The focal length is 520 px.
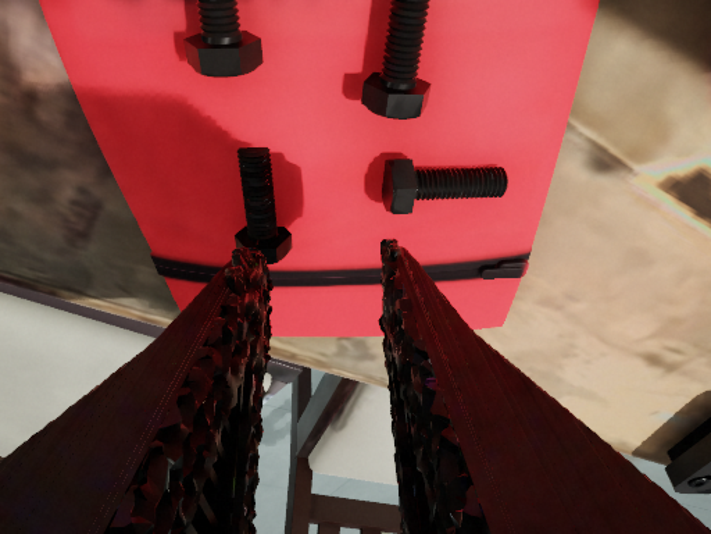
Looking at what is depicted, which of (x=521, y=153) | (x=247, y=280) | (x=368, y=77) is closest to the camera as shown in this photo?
(x=247, y=280)

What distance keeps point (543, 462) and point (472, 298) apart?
0.13m

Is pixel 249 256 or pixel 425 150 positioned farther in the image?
pixel 425 150

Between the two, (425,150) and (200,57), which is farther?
(425,150)

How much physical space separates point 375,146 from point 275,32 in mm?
34

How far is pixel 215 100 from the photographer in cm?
11.3

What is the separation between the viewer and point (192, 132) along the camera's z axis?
118mm

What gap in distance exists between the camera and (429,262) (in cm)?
15.4

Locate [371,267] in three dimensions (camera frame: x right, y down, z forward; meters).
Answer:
(0.005, 0.000, 0.154)

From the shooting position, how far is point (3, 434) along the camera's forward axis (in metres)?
0.74

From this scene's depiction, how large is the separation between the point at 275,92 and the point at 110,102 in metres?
0.04

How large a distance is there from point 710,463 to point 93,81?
0.934 ft

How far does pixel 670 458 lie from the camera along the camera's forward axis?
0.27 meters

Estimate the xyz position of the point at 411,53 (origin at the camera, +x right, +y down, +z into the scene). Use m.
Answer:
(0.011, -0.042, 0.102)

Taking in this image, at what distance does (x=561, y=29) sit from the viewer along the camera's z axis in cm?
11.3

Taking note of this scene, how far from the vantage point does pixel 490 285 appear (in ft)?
0.55

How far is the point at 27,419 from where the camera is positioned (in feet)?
2.35
